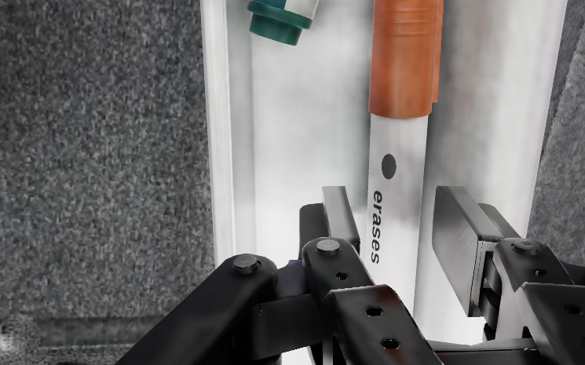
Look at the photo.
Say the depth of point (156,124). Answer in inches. 36.4 inches
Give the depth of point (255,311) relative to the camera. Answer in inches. 4.4 inches
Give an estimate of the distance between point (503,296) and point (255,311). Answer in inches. 2.0 inches
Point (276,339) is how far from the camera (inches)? 4.6 inches
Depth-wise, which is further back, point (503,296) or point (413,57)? Point (413,57)
